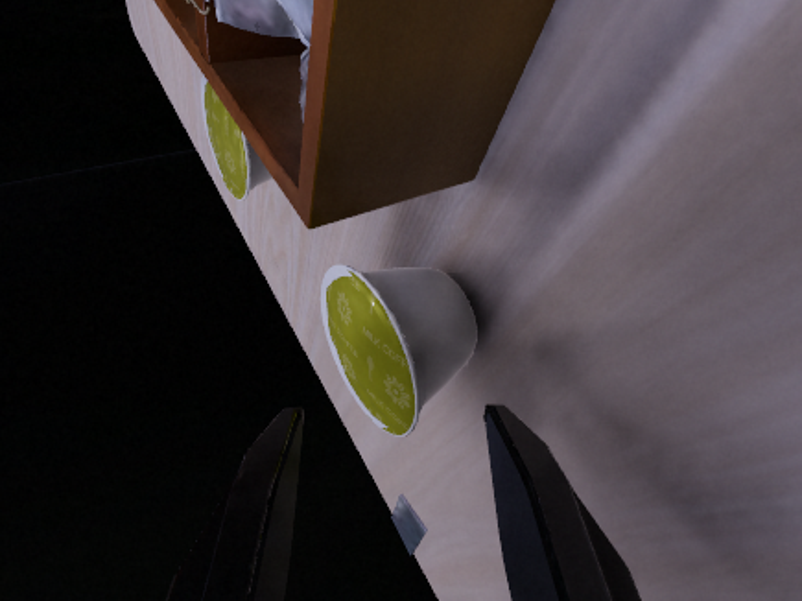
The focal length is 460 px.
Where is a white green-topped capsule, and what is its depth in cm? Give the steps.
Location: (413, 308)
Edge pixels: (399, 267), (399, 436)
Span in the image = 436 − 267 = 169 px
True span ≈ 4.8 cm
Distance from the camera = focal length × true span ÷ span in the image = 460 × 4.8 ÷ 169 = 13.1 cm
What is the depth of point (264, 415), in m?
0.99
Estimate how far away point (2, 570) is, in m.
0.75
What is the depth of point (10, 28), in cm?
130.9
